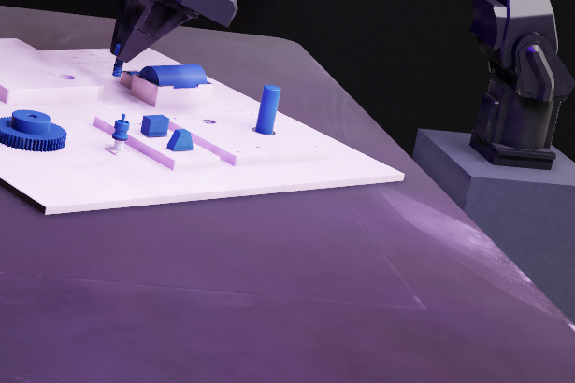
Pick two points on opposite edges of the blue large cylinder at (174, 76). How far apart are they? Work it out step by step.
Real size ≈ 6.3 cm
Edge pixels: (140, 76), (206, 76)
Size in pixels = 206 - 140 = 66 px
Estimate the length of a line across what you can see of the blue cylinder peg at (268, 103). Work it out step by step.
Real size ≈ 4.4 cm
Edge pixels: (263, 133), (272, 85)
Size in pixels = √((272 - 263)² + (133 - 85)²) = 49 px
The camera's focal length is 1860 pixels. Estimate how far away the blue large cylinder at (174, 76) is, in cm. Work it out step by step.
Distance from the camera = focal length · real size / size in pixels = 1860 · 6.3 / 66 = 177.5 cm
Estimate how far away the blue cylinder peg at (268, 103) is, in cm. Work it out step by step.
Distance from the camera = focal length · real size / size in pixels = 1860 · 4.4 / 49 = 167.0 cm
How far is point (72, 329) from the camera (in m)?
1.200
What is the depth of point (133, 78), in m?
1.730
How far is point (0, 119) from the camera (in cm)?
155.5
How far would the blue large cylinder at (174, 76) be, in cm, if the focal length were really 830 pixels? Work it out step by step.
Distance from the camera = focal length · real size / size in pixels = 830 · 6.3 / 66 = 79.2 cm
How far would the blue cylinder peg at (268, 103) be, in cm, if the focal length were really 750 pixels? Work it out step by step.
Distance from the camera = focal length · real size / size in pixels = 750 · 4.4 / 49 = 67.3 cm
